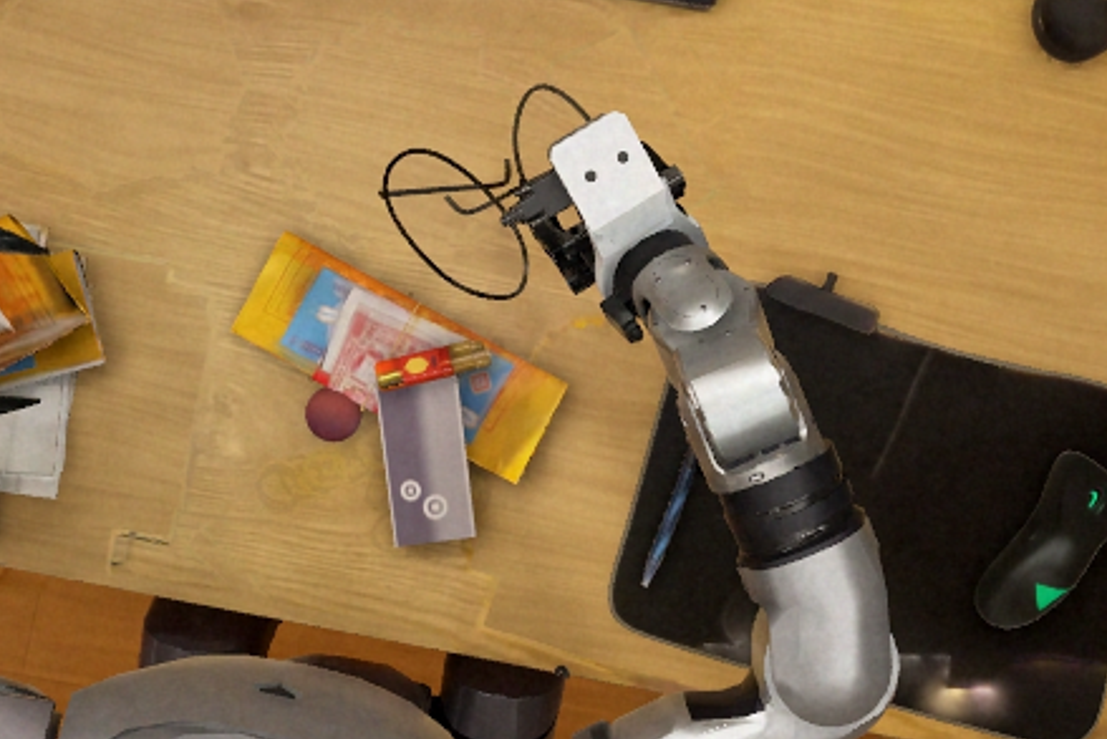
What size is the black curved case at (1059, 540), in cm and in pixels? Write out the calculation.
Physical span ≈ 13.0 cm
Opposite edges: (1005, 627), (1105, 469)
Span in pixels = √((1105 − 1005)² + (627 − 469)²) = 187 px
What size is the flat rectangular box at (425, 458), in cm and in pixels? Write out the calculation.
Physical span ≈ 10.8 cm
Opposite edges: (416, 383), (435, 542)
Span in pixels = √((435 − 416)² + (542 − 383)²) = 160 px
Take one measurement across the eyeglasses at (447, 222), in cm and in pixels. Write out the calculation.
Physical span ≈ 7.6 cm
Opposite edges: (391, 215), (519, 232)
Span in pixels = √((519 − 391)² + (232 − 215)²) = 129 px
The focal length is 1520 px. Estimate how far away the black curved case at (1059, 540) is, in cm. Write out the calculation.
Depth = focal length × physical span ÷ span in pixels = 1520 × 13.0 ÷ 187 = 105.7 cm
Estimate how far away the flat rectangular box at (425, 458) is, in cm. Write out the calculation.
Depth = focal length × physical span ÷ span in pixels = 1520 × 10.8 ÷ 160 = 102.6 cm
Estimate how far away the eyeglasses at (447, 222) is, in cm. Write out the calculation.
Depth = focal length × physical span ÷ span in pixels = 1520 × 7.6 ÷ 129 = 89.6 cm
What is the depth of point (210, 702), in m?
0.771
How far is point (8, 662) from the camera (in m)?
1.797
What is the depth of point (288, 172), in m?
1.068
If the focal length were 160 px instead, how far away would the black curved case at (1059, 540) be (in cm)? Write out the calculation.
Depth = focal length × physical span ÷ span in pixels = 160 × 13.0 ÷ 187 = 11.1 cm
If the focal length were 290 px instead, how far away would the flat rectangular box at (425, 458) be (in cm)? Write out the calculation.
Depth = focal length × physical span ÷ span in pixels = 290 × 10.8 ÷ 160 = 19.6 cm
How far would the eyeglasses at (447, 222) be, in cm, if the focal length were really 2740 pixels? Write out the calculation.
Depth = focal length × physical span ÷ span in pixels = 2740 × 7.6 ÷ 129 = 161.4 cm
